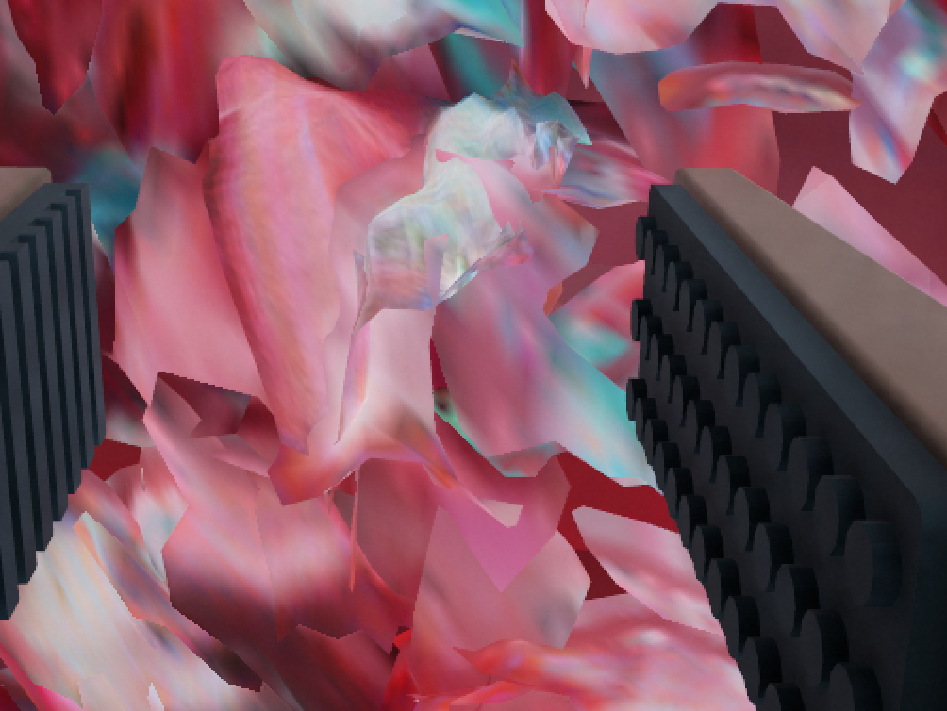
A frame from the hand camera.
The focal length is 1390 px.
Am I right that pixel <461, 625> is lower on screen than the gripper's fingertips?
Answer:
Yes
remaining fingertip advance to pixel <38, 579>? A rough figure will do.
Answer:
3 centimetres
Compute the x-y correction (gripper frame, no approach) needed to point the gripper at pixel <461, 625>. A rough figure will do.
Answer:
1 centimetre right, then 4 centimetres down
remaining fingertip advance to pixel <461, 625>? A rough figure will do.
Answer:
2 centimetres
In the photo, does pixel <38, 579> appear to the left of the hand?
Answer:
Yes
